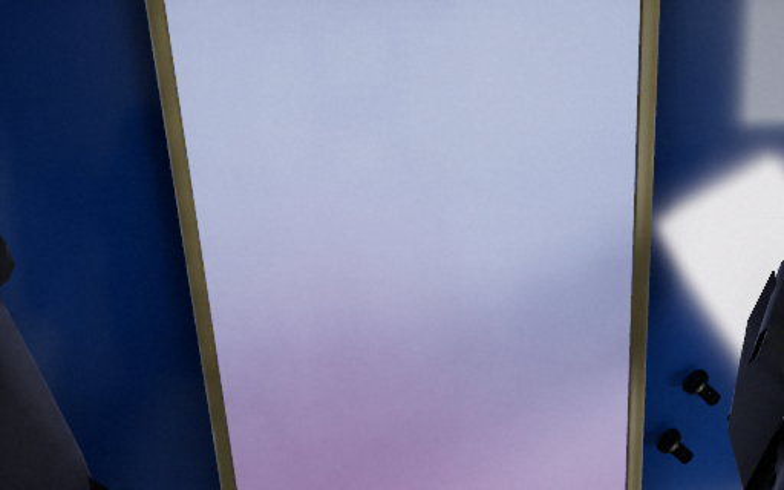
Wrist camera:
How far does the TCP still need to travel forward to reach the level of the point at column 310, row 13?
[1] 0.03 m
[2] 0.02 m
2

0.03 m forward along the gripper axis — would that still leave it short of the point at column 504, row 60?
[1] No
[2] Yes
1

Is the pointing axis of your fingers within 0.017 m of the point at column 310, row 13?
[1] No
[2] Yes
1

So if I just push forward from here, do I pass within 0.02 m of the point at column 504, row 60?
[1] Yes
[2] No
2

